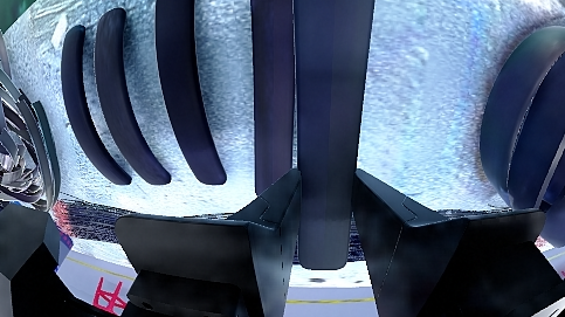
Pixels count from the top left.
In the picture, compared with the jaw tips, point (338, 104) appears higher.
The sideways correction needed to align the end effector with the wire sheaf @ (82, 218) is 11 in to the left.
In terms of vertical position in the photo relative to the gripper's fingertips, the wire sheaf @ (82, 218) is further down.
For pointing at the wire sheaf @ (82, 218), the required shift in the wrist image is down.
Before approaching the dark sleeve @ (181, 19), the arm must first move 3 in to the left and 3 in up.
